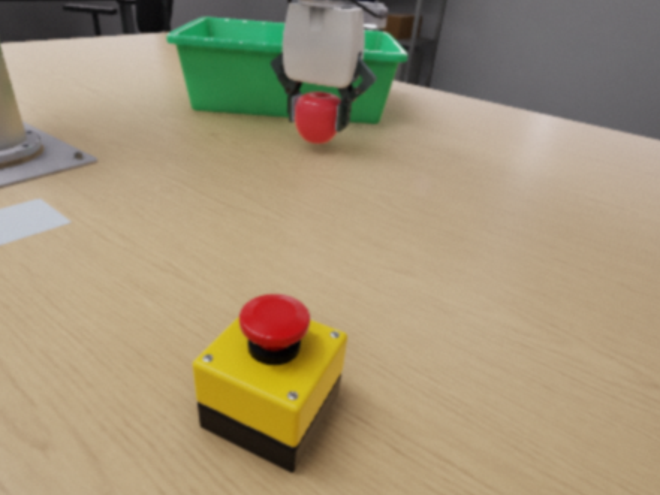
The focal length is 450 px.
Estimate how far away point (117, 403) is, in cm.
29.5
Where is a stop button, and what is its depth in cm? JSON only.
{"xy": [259, 373], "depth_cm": 24.8}
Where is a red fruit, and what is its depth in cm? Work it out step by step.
Location: (322, 111)
Edge pixels: (312, 143), (319, 91)
Size in pixels = sqrt((319 - 312)^2 + (143 - 91)^2) = 52 px
Actual size: about 7.7 cm
Depth = focal length * actual size / size in pixels = 450 * 7.7 / 52 = 66.6 cm
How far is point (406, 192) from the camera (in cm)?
60.6
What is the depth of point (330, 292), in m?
0.411
